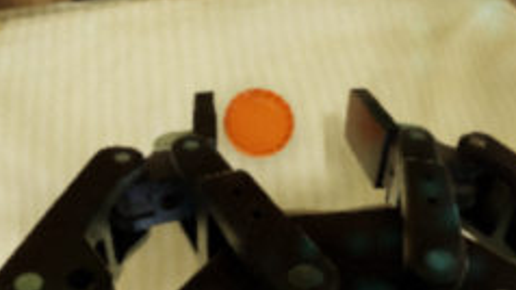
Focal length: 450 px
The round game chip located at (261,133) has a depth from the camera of 19.6 cm.
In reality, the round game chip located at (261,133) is 3.2 cm wide.
